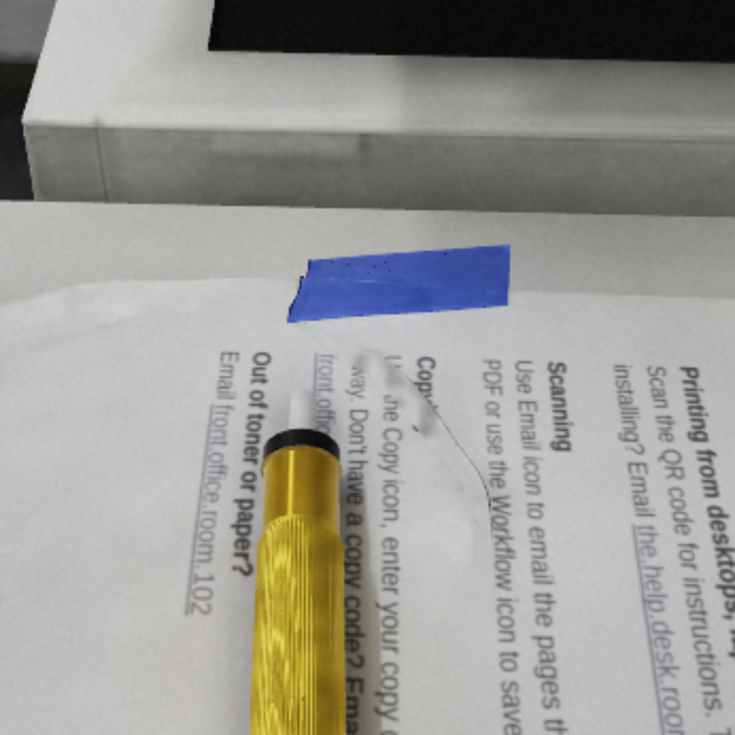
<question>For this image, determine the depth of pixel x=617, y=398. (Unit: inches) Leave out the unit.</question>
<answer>13.6</answer>
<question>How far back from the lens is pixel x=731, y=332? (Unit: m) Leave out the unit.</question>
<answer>0.362</answer>
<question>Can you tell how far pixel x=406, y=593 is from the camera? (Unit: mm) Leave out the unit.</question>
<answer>304</answer>
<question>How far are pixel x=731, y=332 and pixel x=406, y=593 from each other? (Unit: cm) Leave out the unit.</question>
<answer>12.5</answer>
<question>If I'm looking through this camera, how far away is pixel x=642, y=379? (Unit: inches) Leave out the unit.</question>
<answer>13.8</answer>
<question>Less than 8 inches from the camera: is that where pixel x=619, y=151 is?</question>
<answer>No</answer>
